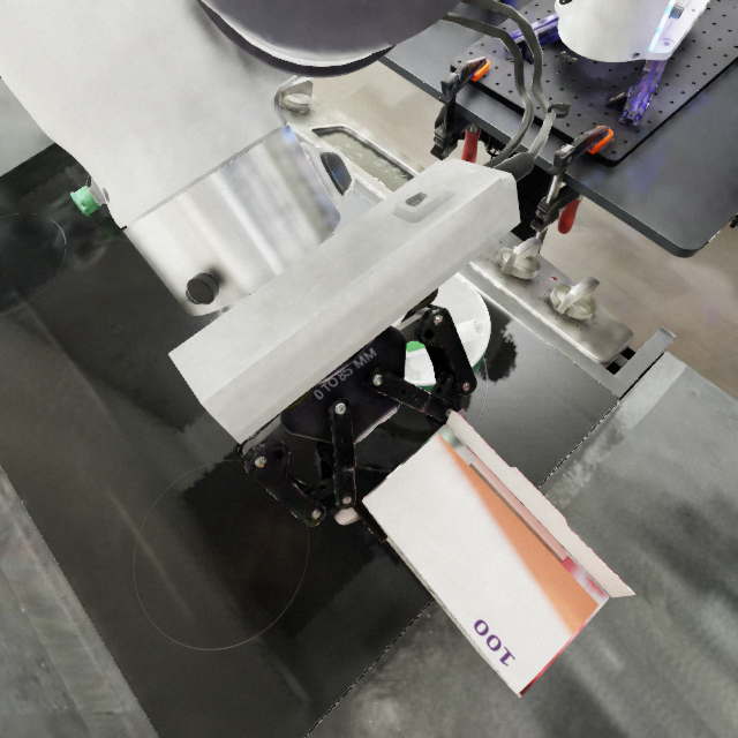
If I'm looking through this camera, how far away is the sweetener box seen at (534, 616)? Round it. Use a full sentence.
The sweetener box seen at (534, 616) has a depth from the camera of 25 cm.

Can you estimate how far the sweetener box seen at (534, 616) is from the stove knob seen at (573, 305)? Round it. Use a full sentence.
The stove knob seen at (573, 305) and the sweetener box seen at (534, 616) are 38 cm apart.

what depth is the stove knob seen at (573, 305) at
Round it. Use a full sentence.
Relative to the camera, the stove knob seen at (573, 305) sits at a depth of 54 cm.

